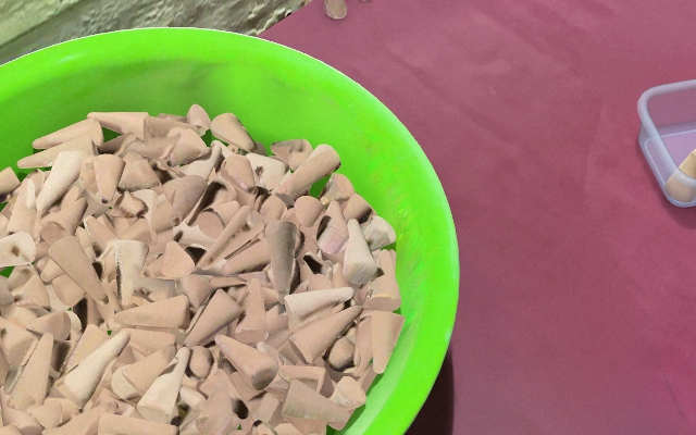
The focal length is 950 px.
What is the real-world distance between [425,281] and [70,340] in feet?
0.575

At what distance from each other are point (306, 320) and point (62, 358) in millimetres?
119

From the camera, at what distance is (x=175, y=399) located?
0.438 meters

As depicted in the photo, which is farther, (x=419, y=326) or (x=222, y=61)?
(x=222, y=61)

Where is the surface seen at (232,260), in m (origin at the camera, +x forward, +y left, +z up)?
(0.470, 0.057, -0.021)

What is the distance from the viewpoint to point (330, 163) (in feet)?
1.687

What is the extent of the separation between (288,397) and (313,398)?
0.012 meters

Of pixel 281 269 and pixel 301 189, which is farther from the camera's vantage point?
pixel 301 189

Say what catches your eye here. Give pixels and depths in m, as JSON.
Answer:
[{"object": "loose cone", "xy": [282, 248], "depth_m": 0.472}]

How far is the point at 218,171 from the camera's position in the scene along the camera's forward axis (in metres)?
0.520

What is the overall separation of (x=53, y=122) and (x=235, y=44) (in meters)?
0.113

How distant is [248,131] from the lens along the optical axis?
553 millimetres

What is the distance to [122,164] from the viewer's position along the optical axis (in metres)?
0.507

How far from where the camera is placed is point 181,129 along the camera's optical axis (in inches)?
20.81

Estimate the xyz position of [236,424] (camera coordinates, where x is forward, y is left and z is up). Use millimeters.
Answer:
(465, 55, -102)

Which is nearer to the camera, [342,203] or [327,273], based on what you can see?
[327,273]

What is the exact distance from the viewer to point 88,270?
1.541 ft

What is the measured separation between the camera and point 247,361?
441mm
